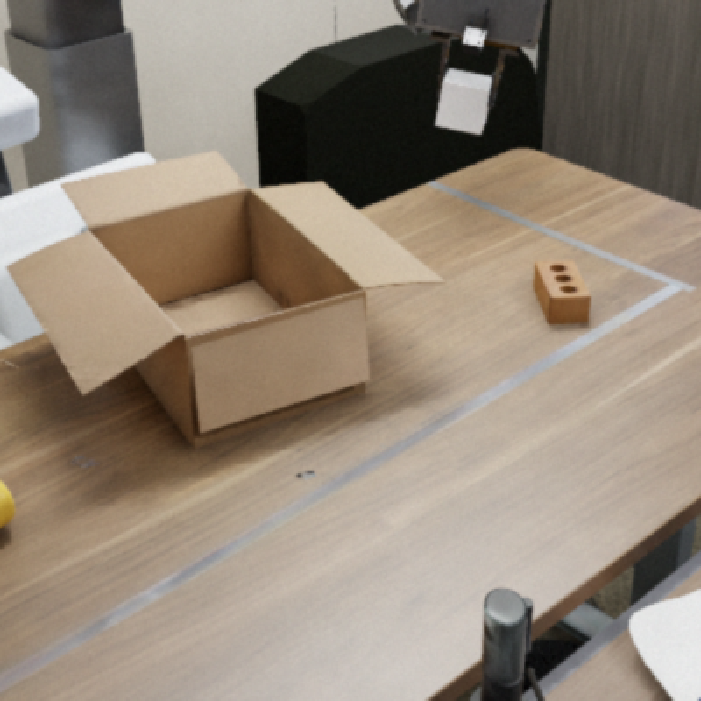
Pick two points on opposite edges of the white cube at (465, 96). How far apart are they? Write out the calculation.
Actual span ≈ 8.6 cm
Edges: (458, 131), (470, 72)
Span in pixels = √((470 - 458)² + (131 - 72)²) = 60 px
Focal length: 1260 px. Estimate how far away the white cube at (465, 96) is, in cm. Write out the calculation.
Distance from the camera = focal length × actual span / span in pixels = 1260 × 8.6 / 60 = 180.6 cm
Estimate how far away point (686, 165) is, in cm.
312.4
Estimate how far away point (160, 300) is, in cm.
157.3
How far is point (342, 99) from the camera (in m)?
2.76
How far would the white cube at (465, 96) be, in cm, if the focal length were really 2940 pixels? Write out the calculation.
Distance from the camera = focal length × actual span / span in pixels = 2940 × 8.6 / 60 = 421.4 cm
